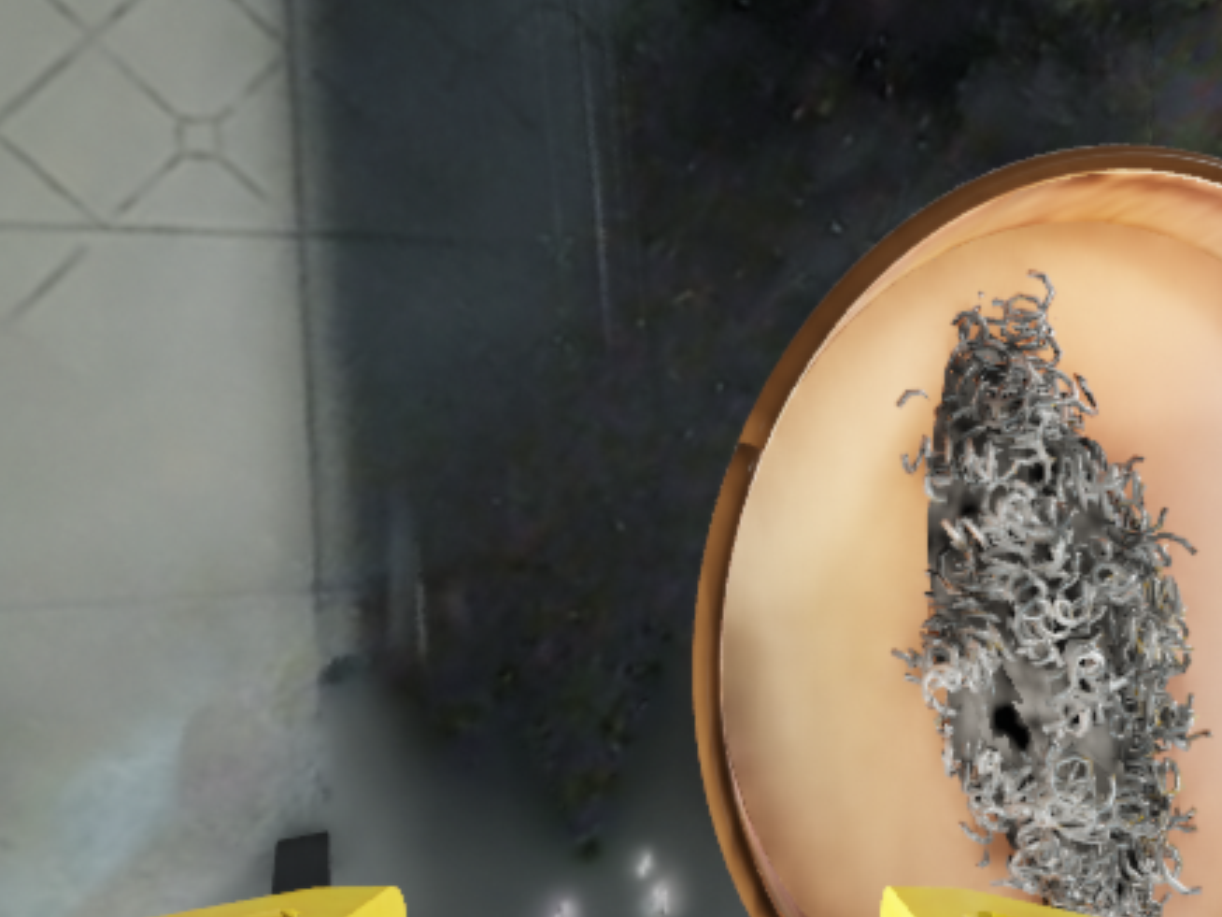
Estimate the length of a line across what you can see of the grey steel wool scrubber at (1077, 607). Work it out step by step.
Physical size ≈ 3.3 cm
Edge pixels: (925, 621), (1182, 598)
Size in pixels = sqrt((1182 - 925)^2 + (621 - 598)^2) = 258 px
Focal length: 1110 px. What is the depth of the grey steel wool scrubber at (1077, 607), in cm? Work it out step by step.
Depth = focal length * physical size / size in pixels = 1110 * 3.3 / 258 = 14.2 cm
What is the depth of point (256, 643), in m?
0.94
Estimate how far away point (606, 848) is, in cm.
105.7
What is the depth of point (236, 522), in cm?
92.9
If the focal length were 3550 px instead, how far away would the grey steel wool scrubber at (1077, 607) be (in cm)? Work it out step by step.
Depth = focal length * physical size / size in pixels = 3550 * 3.3 / 258 = 45.4 cm
